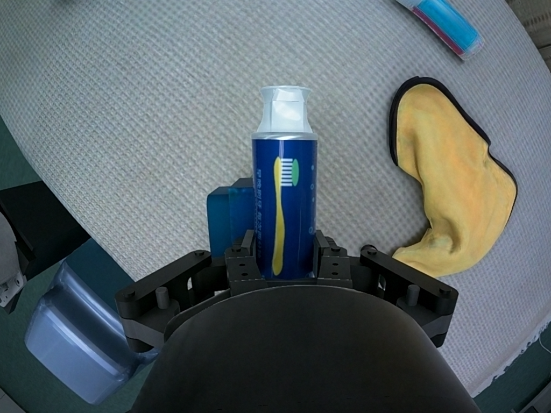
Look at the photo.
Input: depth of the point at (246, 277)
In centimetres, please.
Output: ~10.1 cm
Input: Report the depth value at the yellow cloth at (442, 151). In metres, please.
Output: ~0.292 m
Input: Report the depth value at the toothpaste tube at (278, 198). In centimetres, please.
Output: ~14.9 cm
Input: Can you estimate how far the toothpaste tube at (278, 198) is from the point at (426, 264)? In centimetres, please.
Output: ~24.5 cm
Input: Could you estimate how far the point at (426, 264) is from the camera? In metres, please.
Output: ~0.298 m
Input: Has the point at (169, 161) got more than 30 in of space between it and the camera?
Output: no
